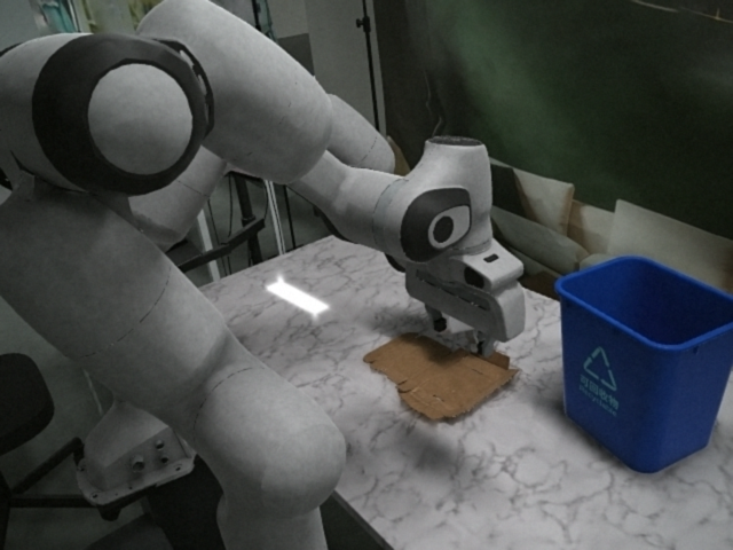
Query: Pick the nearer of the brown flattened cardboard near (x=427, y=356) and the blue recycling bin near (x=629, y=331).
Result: The blue recycling bin
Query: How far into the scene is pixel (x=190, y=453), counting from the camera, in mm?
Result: Roughly 1041 millimetres
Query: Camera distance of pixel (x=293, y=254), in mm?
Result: Roughly 1773 millimetres
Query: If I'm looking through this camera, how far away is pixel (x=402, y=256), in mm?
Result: Roughly 709 millimetres
